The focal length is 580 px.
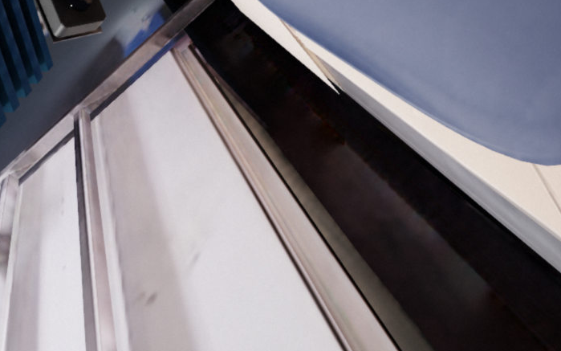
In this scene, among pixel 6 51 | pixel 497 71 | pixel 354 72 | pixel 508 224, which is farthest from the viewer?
pixel 354 72

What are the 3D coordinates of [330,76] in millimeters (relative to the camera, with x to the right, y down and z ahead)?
(63, -125, 734)

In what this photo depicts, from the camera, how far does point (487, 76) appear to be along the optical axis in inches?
4.32

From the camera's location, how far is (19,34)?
0.081 metres

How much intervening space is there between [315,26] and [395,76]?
0.181 feet

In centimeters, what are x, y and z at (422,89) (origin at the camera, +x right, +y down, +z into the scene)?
(3.6, -2.1, 14.4)

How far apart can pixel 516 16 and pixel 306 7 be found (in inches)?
4.92

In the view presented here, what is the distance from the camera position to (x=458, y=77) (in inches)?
4.84

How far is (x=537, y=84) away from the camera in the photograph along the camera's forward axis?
3.68 inches

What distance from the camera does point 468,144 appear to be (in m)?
0.332

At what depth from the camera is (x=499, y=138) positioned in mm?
115

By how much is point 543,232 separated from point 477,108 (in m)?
0.266

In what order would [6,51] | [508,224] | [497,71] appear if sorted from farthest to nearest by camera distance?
[508,224], [497,71], [6,51]

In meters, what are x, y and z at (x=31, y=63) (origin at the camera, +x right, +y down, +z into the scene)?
(-0.035, -0.016, 0.084)

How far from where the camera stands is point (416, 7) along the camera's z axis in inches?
4.87

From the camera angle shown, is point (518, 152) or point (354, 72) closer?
point (518, 152)

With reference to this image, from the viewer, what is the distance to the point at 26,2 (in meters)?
0.083

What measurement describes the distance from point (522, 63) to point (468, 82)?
25mm

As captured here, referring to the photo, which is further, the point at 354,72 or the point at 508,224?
the point at 354,72

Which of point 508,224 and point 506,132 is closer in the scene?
point 506,132

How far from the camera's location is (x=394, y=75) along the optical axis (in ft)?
0.512

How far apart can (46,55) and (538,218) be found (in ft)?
0.981
